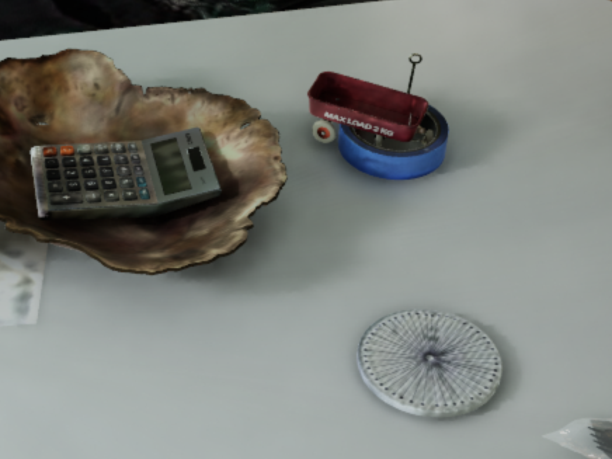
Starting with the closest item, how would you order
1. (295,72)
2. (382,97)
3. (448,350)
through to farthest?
1. (448,350)
2. (382,97)
3. (295,72)

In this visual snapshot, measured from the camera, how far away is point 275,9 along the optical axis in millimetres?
1716

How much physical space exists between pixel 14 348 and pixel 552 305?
1.327 feet

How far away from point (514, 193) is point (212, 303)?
0.956 feet

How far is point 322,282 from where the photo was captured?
1005 millimetres

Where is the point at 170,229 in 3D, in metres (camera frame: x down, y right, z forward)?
(0.000, -0.106, 1.015)

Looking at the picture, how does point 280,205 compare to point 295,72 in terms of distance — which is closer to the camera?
point 280,205

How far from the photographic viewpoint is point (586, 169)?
3.743ft

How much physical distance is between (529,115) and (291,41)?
0.803 feet

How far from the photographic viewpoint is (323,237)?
41.21 inches

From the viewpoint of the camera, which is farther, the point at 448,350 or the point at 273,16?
the point at 273,16

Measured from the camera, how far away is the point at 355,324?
0.971 meters

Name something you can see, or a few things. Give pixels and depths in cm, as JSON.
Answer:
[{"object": "white round coaster", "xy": [420, 358], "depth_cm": 93.7}, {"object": "blue tape roll", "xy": [393, 170], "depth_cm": 110.4}, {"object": "grey calculator", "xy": [129, 173], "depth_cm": 103.9}, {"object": "red wagon", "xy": [333, 89], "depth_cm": 115.5}]

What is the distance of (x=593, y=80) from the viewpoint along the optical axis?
49.27 inches

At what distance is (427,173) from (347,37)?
9.00 inches

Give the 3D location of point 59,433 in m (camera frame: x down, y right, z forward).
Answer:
(0.137, -0.165, 0.872)

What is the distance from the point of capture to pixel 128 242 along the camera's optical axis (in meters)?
0.997

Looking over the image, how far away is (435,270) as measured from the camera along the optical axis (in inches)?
40.35
